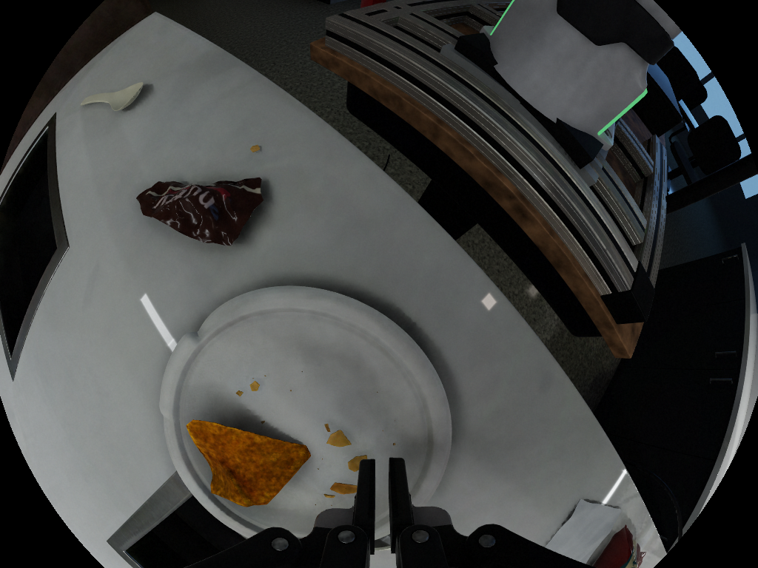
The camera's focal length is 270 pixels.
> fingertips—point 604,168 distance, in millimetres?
About 324mm.
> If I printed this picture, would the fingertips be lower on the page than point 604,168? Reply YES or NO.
YES.
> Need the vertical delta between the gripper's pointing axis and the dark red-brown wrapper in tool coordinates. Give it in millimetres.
Roughly 119mm up.
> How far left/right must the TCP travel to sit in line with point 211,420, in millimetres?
About 89mm to the left, I think.
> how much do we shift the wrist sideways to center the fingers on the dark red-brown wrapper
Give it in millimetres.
Just about 91mm to the left.
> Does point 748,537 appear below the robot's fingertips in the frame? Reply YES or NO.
YES.
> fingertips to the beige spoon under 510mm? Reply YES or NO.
YES
